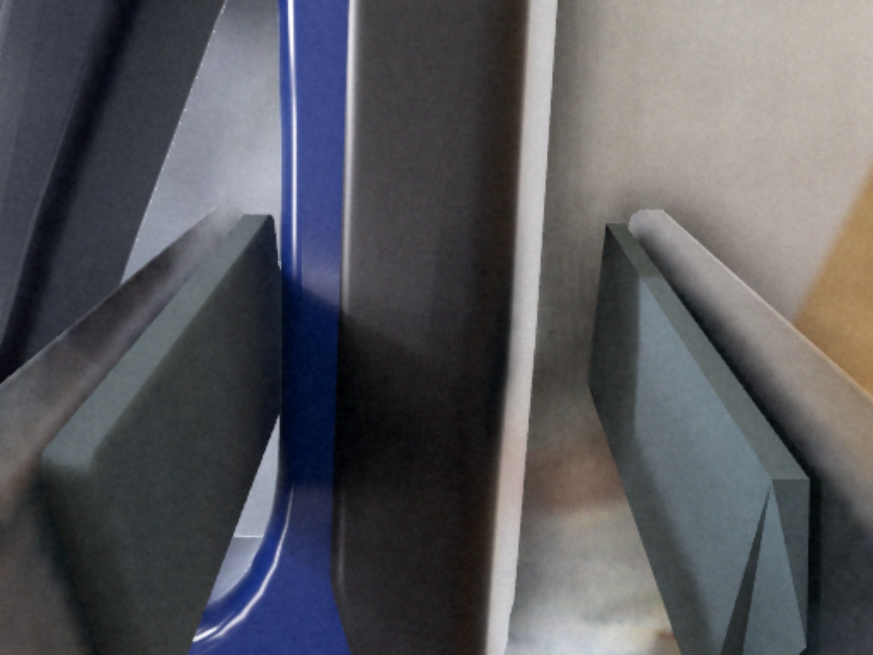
Across and up/down, how far is pixel x=144, y=135 from where the TCP is pointing in mm? Use signs: + is left and down. (+35, -17)
How far ahead of your fingertips is pixel x=133, y=214, counting only the way the gripper faces in mm? 11
how much distance between gripper fingers and pixel x=70, y=24
Measure in mm. 48
